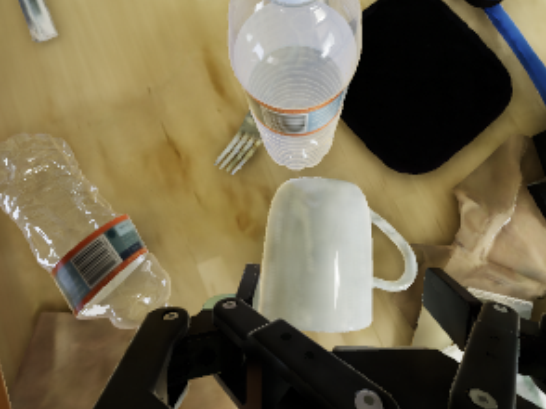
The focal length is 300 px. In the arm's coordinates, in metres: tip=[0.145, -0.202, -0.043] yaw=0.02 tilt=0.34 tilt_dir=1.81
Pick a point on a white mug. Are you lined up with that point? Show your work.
White mug: at (298, 248)
Going straight down, the gripper lands at: (335, 266)
Error right in the picture ~ -0.023 m
Error up in the picture ~ 0.010 m
Picture right, in the arm's axes = (cos(yaw), sin(yaw)) = (cos(0.02), sin(0.02)) = (1.000, 0.020)
Picture up, in the arm's axes = (-sin(yaw), cos(yaw)) = (-0.020, 1.000)
Move = error right * picture right + error up * picture up = -0.023 * (1.000, 0.020) + 0.010 * (-0.020, 1.000) = (-0.023, 0.010) m
New position = tip + move = (0.145, -0.202) + (-0.023, 0.010) = (0.122, -0.192) m
Distance to move = sqrt((-0.023)**2 + 0.010**2) = 0.025 m
Lined up (within 0.02 m)? 0.025 >= 0.02, so no
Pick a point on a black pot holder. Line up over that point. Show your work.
Black pot holder: at (403, 79)
Going straight down, the gripper lands at: (335, 266)
Error right in the picture ~ 0.072 m
Error up in the picture ~ 0.169 m
Picture right, in the arm's axes = (cos(yaw), sin(yaw)) = (cos(0.02), sin(0.02)) = (1.000, 0.020)
Picture up, in the arm's axes = (-sin(yaw), cos(yaw)) = (-0.020, 1.000)
Move = error right * picture right + error up * picture up = 0.072 * (1.000, 0.020) + 0.169 * (-0.020, 1.000) = (0.069, 0.170) m
New position = tip + move = (0.145, -0.202) + (0.069, 0.170) = (0.214, -0.032) m
Distance to move = sqrt(0.069**2 + 0.170**2) = 0.183 m
Lined up already (within 0.02 m)? 0.183 >= 0.02, so no
